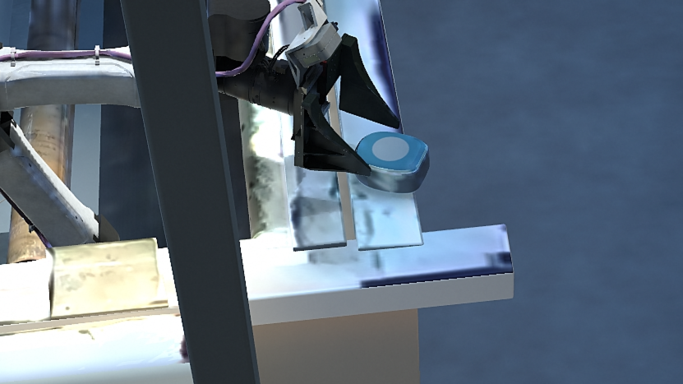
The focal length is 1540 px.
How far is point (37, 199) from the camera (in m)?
1.879
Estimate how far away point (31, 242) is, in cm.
218.1
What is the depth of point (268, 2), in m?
1.739
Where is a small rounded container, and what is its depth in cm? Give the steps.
Position in the image: (402, 175)
Edges: (385, 192), (397, 133)
Span in the image = sqrt((397 - 385)^2 + (192 - 133)^2) = 60 px
Physical span: about 7.4 cm
Depth = focal length * physical span / span in the image = 1540 * 7.4 / 60 = 189.9 cm
